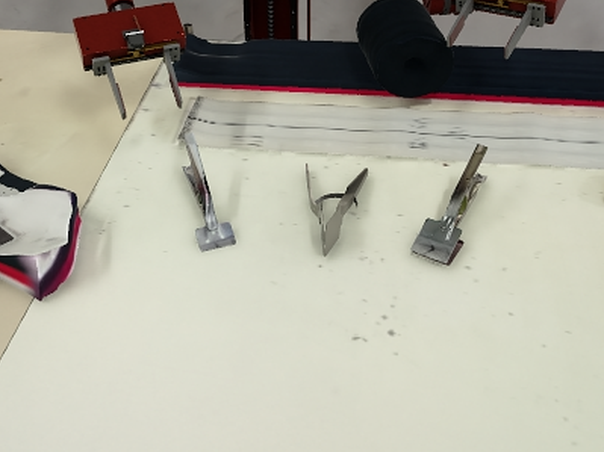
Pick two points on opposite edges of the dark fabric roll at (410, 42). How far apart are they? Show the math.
True span ≈ 12.8 cm
Opposite edges: (369, 64), (438, 29)
Span in the image = sqrt((438 - 369)^2 + (64 - 29)^2) = 77 px
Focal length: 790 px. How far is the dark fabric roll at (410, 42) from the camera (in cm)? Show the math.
Depth = focal length * true span / span in the image = 790 * 12.8 / 77 = 131.3 cm
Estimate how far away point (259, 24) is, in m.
2.060
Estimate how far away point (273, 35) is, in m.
2.044
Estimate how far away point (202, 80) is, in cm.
144.5
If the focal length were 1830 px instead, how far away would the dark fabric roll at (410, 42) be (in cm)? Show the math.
Depth = focal length * true span / span in the image = 1830 * 12.8 / 77 = 304.2 cm
